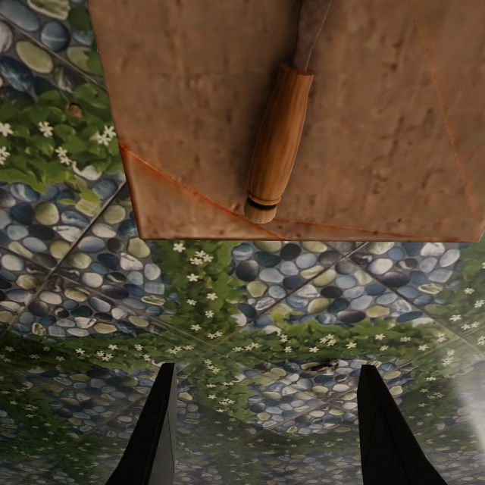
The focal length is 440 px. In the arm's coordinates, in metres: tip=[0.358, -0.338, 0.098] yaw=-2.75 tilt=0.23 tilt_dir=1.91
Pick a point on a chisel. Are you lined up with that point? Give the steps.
Chisel: pixel (287, 104)
Going straight down, the gripper lands at: (259, 141)
Gap right in the image ≈ 0.012 m
Gap up in the image ≈ 0.020 m
Image right, in the arm's axes = (cos(yaw), sin(yaw)) = (cos(-2.75), sin(-2.75)) = (-0.924, -0.382)
Image up, in the arm's axes = (-sin(yaw), cos(yaw)) = (0.382, -0.924)
Move = gap right × image right + gap up × image up = 0.012 × (-0.924, -0.382) + 0.020 × (0.382, -0.924) = (-0.003, -0.023) m
Goal = tip + move = (0.358, -0.338) + (-0.003, -0.023) = (0.355, -0.361) m
Distance to move = √((-0.003)² + (-0.023)²) = 0.023 m
Lined up (within 0.02 m)? 0.023 ≥ 0.02, so no
